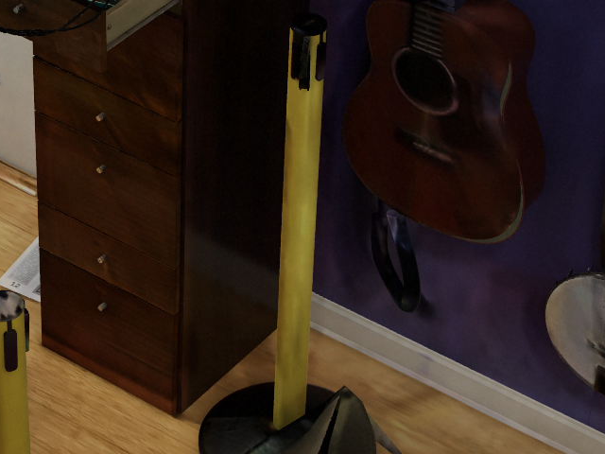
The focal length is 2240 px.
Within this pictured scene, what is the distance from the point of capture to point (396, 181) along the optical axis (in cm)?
421.9

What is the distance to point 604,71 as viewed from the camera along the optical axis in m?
4.012

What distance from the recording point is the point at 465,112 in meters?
4.037

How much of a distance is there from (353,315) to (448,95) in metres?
0.835

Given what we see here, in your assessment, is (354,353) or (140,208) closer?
(140,208)

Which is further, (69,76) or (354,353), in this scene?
(354,353)

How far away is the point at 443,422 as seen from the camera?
460.4 cm

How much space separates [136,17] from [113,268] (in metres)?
0.712

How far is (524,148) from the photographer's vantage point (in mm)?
4062

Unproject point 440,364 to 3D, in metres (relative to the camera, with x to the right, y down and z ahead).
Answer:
(0.286, 0.286, 4.647)

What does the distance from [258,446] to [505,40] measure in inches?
38.36

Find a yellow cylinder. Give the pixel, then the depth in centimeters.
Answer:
(302, 131), 400.1 centimeters

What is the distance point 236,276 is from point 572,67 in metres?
0.890

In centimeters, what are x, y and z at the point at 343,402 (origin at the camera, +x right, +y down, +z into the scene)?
(7.9, 33.6, 428.7)

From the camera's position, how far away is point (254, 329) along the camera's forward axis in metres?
4.722

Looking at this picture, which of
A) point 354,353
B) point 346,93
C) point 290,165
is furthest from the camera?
point 354,353

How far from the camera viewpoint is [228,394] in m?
4.643

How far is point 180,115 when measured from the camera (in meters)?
4.124
